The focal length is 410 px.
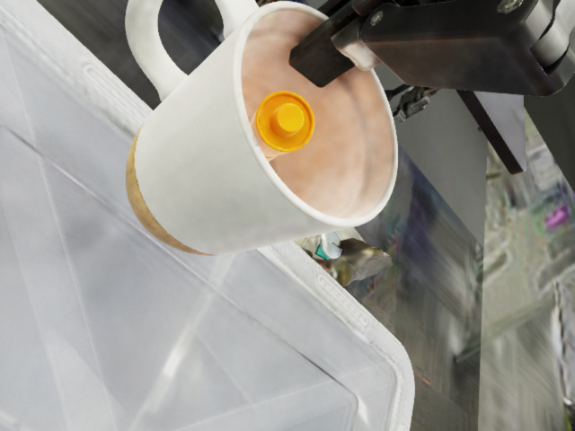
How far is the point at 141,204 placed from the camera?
0.190 meters

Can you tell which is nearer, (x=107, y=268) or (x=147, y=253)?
(x=107, y=268)

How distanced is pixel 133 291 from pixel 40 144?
116mm

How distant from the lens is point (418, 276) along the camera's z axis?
69.28 inches

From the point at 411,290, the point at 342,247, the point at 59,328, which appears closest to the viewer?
the point at 59,328

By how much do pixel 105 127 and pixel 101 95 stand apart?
0.023m

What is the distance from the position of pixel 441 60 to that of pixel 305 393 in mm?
328

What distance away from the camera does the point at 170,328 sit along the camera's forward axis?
0.301 metres

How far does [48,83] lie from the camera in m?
0.281

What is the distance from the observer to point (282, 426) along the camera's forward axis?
1.139 feet

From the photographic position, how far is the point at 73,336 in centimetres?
25.8

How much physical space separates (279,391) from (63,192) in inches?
9.29

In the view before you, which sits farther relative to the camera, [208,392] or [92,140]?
[208,392]

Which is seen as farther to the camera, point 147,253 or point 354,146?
point 147,253

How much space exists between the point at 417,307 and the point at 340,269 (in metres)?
0.578

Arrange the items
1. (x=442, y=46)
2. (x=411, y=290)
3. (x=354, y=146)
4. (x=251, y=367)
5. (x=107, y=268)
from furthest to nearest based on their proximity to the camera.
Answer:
(x=411, y=290) → (x=251, y=367) → (x=107, y=268) → (x=354, y=146) → (x=442, y=46)

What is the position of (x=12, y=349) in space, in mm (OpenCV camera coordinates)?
(-160, 78, 236)

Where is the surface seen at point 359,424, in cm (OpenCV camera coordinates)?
(7.2, 20.9, 40.5)

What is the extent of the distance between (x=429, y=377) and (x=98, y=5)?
1.687m

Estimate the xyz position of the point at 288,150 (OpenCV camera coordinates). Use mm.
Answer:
(0, -20, 126)

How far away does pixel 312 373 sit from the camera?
0.380 meters

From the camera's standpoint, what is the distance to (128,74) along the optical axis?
1035 mm

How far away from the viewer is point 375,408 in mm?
427
